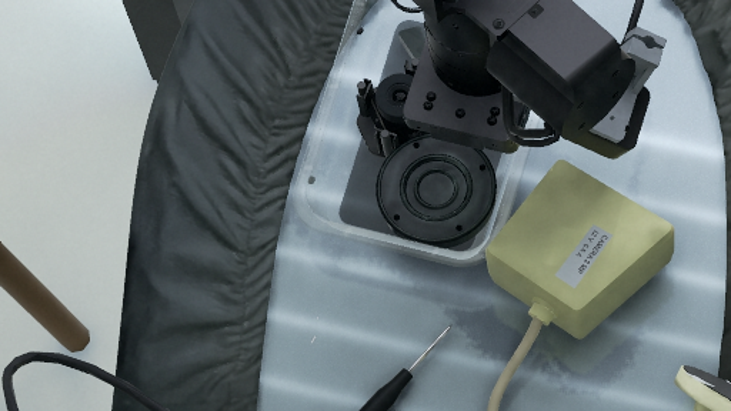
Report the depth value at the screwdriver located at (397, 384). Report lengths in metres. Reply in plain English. It's 1.66 metres away.
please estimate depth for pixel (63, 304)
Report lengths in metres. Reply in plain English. Around 2.14 metres.
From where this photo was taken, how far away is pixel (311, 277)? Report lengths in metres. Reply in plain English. About 1.71 metres from the camera.
